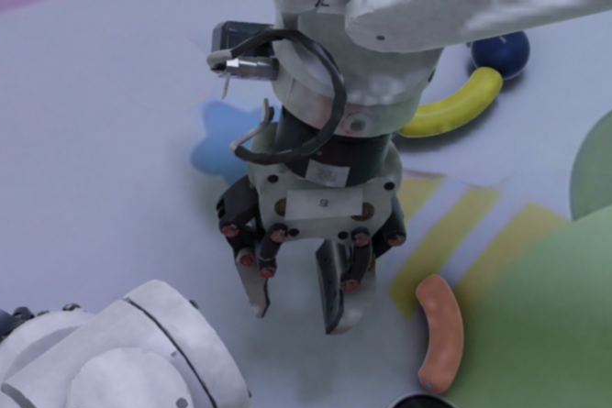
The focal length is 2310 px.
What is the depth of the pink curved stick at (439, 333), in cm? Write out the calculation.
Real size ≈ 6.9 cm
Edges: (438, 275), (442, 392)
Apparent size = sqrt((442 - 438)^2 + (392 - 275)^2) = 117 px
Distance = focal length * real size / apparent size = 2310 * 6.9 / 117 = 136.2 cm
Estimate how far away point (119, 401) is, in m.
0.950
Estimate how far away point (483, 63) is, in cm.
135.7
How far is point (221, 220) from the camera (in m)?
1.189
